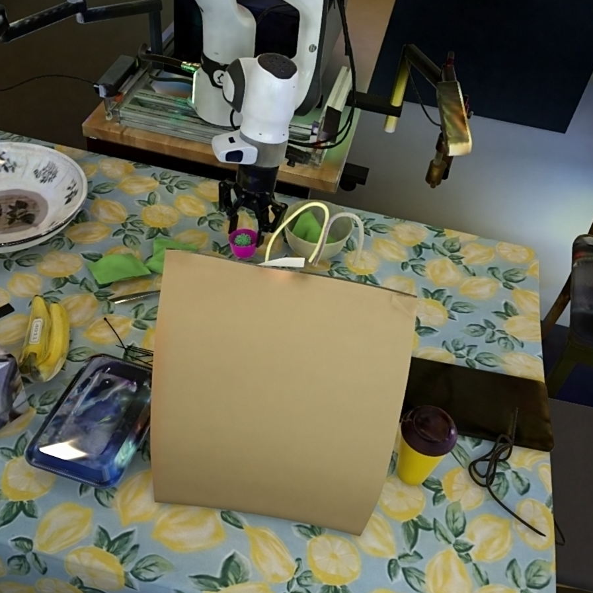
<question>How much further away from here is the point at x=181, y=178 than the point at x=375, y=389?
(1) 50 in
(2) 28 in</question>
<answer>(2)</answer>
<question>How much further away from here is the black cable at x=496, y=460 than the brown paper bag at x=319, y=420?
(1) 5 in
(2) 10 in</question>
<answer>(2)</answer>
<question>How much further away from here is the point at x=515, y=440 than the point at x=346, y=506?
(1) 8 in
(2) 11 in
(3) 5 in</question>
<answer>(1)</answer>
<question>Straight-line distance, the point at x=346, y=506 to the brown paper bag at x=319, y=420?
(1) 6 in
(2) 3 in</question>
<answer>(1)</answer>
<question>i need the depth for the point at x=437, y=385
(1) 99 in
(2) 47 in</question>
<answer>(2)</answer>
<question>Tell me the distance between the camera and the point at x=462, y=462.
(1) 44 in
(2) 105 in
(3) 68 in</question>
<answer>(1)</answer>
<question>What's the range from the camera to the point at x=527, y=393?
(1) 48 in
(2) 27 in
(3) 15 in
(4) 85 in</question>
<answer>(1)</answer>
